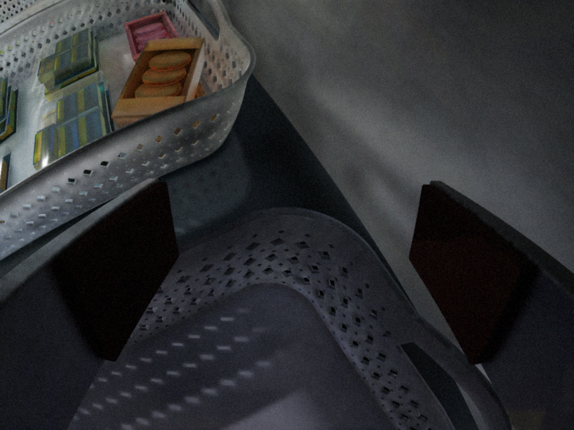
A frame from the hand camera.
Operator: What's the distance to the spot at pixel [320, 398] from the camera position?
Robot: It's about 143 millimeters away.
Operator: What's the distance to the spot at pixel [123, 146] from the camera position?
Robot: It's about 131 millimeters away.
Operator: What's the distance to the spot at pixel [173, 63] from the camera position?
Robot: It's about 178 millimeters away.
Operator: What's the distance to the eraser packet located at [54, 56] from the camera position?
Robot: It's about 185 millimeters away.
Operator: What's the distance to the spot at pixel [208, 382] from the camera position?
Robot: It's about 139 millimeters away.
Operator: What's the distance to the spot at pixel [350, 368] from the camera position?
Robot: It's about 152 millimeters away.
